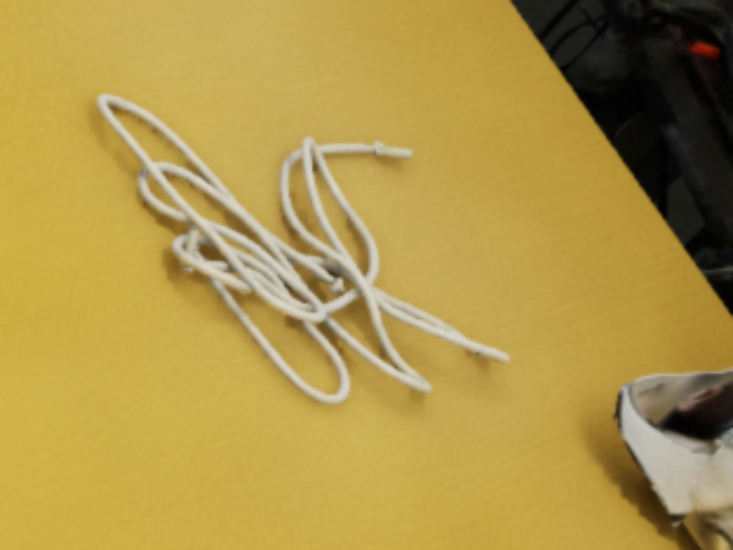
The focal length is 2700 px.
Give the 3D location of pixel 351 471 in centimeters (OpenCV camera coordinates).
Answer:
(-0.9, 11.9, 164.8)

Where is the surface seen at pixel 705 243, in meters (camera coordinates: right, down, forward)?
(0.285, -0.027, 2.287)

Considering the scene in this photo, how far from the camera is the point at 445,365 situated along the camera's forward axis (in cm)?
177.3

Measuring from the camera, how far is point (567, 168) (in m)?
2.02

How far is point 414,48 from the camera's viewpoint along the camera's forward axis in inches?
78.84

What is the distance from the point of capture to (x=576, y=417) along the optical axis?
5.978ft

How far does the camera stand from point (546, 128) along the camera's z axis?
6.688 ft

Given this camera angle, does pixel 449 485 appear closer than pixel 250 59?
Yes

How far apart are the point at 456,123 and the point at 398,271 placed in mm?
199

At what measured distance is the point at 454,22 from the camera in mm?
2060

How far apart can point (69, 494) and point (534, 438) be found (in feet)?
1.30

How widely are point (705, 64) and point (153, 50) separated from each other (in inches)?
23.23

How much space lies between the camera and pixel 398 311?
1742 millimetres

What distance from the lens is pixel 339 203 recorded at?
5.955ft

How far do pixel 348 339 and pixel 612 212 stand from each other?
377mm
